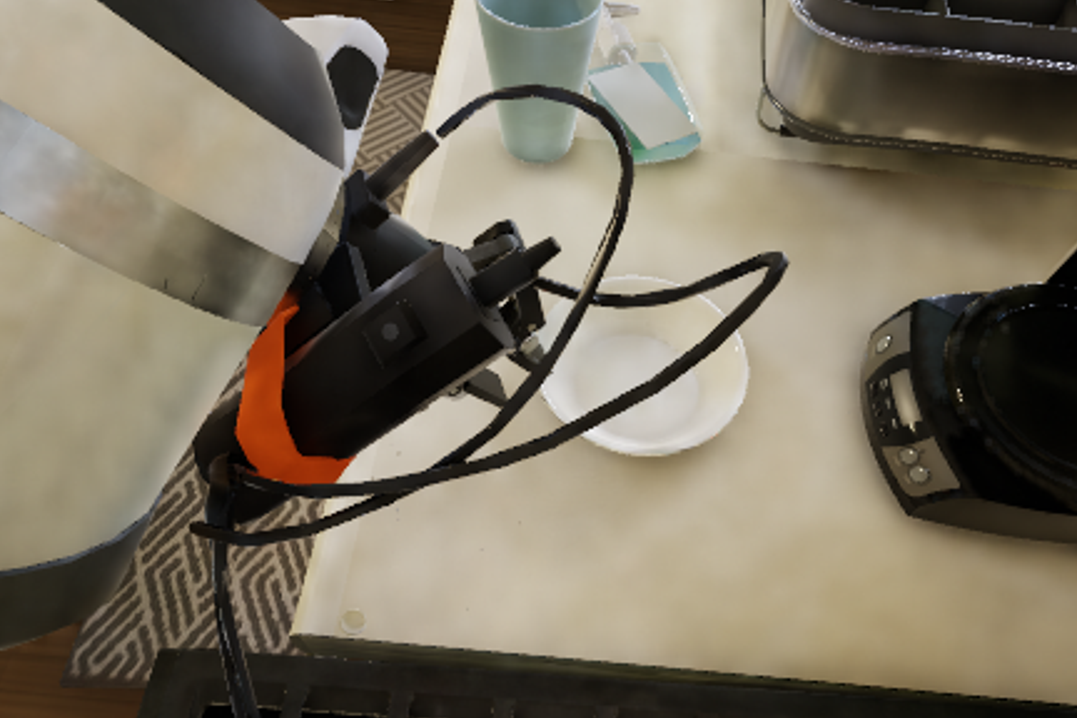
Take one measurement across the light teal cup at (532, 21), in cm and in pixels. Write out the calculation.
Physical size ≈ 7.9 cm
Opposite edges: (479, 18), (597, 25)
Size in pixels = sqrt((597 - 479)^2 + (25 - 18)^2) = 118 px
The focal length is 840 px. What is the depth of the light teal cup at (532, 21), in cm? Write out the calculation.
Depth = focal length * physical size / size in pixels = 840 * 7.9 / 118 = 56.2 cm
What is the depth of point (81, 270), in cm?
17.3
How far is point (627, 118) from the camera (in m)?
0.640
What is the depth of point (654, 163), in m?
0.676
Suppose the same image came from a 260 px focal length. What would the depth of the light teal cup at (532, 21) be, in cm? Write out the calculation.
Depth = focal length * physical size / size in pixels = 260 * 7.9 / 118 = 17.4 cm
